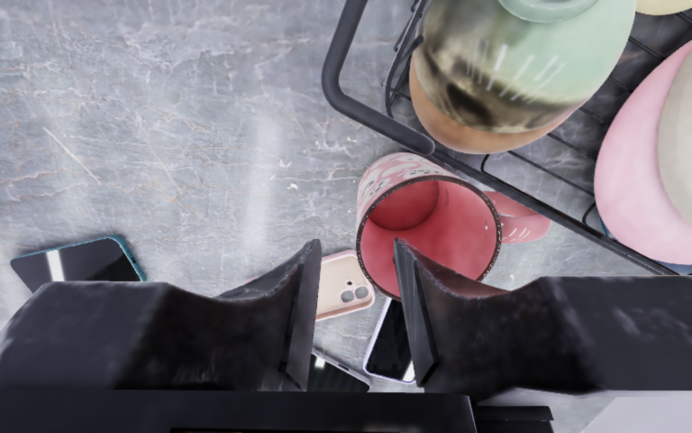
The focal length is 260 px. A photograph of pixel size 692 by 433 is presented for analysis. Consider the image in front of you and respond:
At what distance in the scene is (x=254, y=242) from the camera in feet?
0.971

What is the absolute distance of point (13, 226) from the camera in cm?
30.2

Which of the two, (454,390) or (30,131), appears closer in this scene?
(454,390)

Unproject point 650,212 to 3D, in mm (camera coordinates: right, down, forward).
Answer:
(250, -3, 211)

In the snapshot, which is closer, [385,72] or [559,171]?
[385,72]

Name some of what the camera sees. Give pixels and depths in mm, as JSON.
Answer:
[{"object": "black wire basket", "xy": [331, 67], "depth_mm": 60}, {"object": "purple phone case", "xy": [369, 348], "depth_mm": 330}, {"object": "pink bowl", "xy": [627, 216], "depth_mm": 219}]

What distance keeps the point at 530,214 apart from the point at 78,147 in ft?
1.379

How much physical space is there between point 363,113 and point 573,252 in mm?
337

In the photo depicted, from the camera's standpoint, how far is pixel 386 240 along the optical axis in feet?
0.827

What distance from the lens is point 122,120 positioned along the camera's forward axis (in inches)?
10.01

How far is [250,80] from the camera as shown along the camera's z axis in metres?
0.237

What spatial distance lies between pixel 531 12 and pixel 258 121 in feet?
0.704

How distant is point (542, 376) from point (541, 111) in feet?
0.554

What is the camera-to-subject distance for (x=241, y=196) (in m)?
0.277

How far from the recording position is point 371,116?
2.47 inches

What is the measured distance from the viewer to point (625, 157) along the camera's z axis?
20.5cm

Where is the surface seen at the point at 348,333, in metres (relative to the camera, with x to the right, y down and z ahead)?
(0.003, 0.153, 0.337)

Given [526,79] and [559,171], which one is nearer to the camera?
[526,79]
